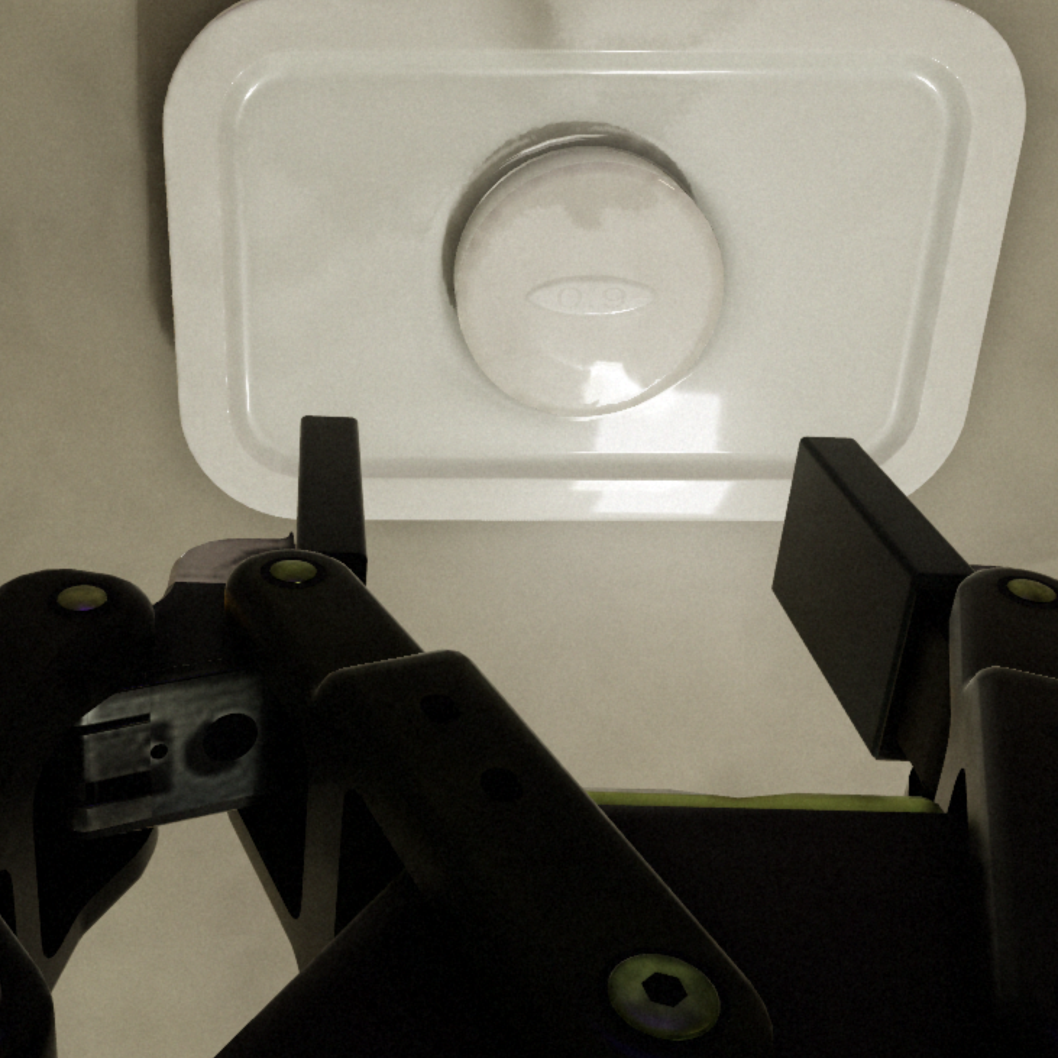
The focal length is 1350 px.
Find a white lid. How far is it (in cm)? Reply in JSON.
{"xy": [720, 217], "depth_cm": 25.8}
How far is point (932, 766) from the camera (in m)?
0.13
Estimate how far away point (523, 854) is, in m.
0.08
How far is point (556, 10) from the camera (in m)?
0.24
